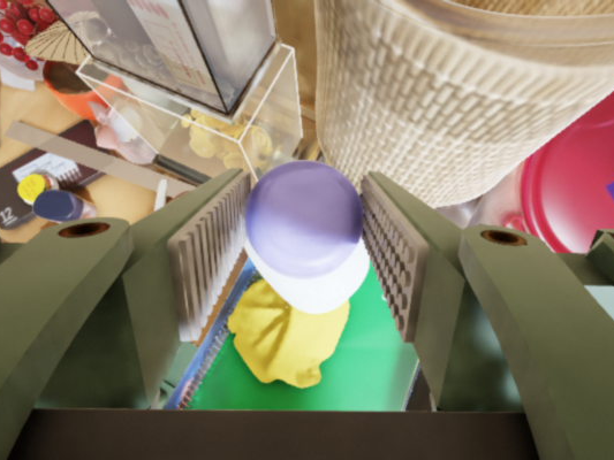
Prompt: Are the camera and the long ruler at pixel (x=66, y=148) separated by more than 30 centimeters? Reply YES or NO.
Response: YES

Prompt: If you stretched a string from the long ruler at pixel (x=66, y=148) straight to the yellow figurine display at pixel (x=225, y=146), how long would it be?
Response: 34.9 centimeters

Prompt: Report the depth value at the yellow figurine display at pixel (x=225, y=146).
Response: 34.1 centimeters

Prompt: How much larger is the depth of the point at (x=161, y=197) than that of the point at (x=157, y=352)?
Response: 43.9 centimeters

Prompt: Report the point-to-point distance between the point at (x=401, y=230) and the point at (x=157, y=352).
Response: 5.1 centimeters

Prompt: When you look at this photo, can you tell me which of the two, the point at (x=61, y=119) or the point at (x=401, y=230), is positioned farther away from the camera that took it?
Response: the point at (x=61, y=119)

